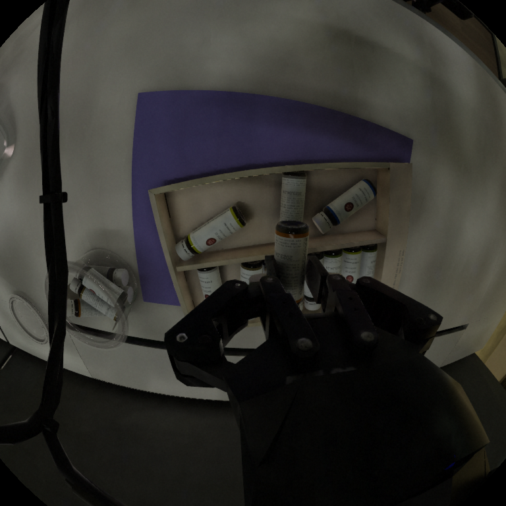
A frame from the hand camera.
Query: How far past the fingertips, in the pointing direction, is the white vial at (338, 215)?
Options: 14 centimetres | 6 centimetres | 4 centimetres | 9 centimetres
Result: 6 centimetres
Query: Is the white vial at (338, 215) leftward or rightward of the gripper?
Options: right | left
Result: right
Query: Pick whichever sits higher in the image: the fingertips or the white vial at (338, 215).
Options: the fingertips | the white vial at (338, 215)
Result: the white vial at (338, 215)
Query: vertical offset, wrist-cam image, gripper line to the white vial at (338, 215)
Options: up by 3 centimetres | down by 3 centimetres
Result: up by 3 centimetres
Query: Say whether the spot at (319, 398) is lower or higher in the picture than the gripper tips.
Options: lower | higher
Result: lower
